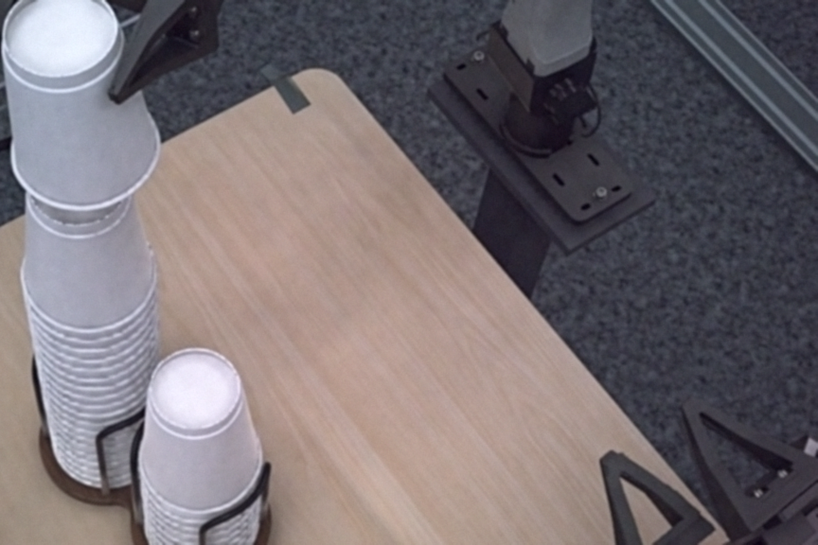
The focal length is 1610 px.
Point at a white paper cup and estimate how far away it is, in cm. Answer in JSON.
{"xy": [187, 436], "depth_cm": 104.7}
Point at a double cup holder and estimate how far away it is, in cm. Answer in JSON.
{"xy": [125, 494], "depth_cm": 125.9}
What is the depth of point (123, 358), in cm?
108.8
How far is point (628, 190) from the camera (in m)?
1.412
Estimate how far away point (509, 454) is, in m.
1.312
